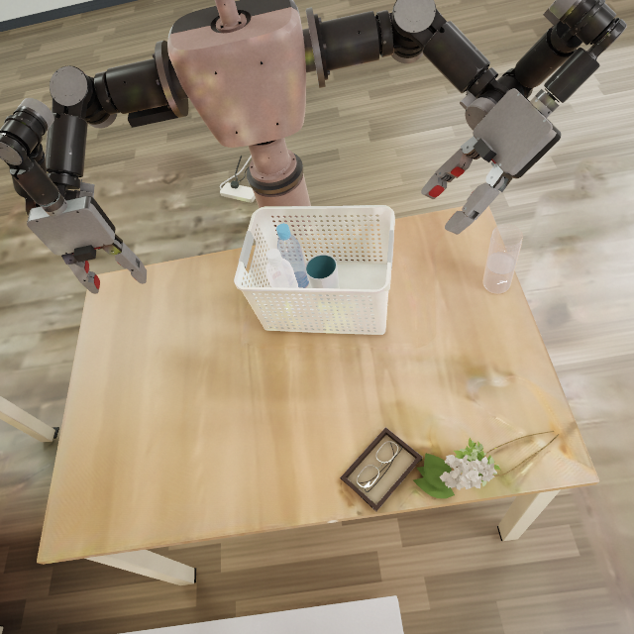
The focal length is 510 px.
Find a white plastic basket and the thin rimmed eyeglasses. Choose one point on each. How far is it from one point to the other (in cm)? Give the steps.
White plastic basket: at (360, 284), depth ~ 136.7 cm
Thin rimmed eyeglasses: at (366, 475), depth ~ 107.5 cm
Difference in the image plane ~ 41.9 cm
Depth difference = 136.7 - 107.5 = 29.2 cm
Total distance = sqrt(difference in the image plane**2 + depth difference**2) = sqrt(41.9**2 + 29.2**2) = 51.1 cm
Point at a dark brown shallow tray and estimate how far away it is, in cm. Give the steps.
Position in the image: (408, 455)
Edges: (358, 495), (404, 441)
Size in pixels = sqrt((404 - 358)**2 + (495 - 441)**2) = 71 px
True size ~ 14.9 cm
Distance from the camera = focal length * true size / size in pixels = 510 * 14.9 / 71 = 107.0 cm
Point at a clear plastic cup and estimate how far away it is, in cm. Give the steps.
Position in the image: (505, 263)
Edges: (487, 254), (516, 262)
Size in pixels = sqrt((516 - 487)**2 + (262 - 254)**2) = 30 px
True size ~ 6.8 cm
Distance from the camera = focal length * true size / size in pixels = 510 * 6.8 / 30 = 115.6 cm
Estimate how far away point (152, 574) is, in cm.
149.3
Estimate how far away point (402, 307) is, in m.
1.312
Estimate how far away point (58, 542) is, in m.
1.128
